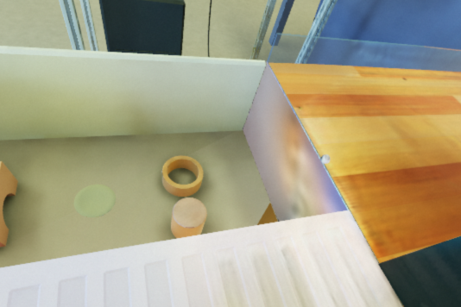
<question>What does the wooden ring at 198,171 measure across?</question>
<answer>3.8 cm</answer>
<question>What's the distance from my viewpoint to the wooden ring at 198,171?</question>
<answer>26.0 cm</answer>
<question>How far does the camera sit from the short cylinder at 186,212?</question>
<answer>21.3 cm</answer>
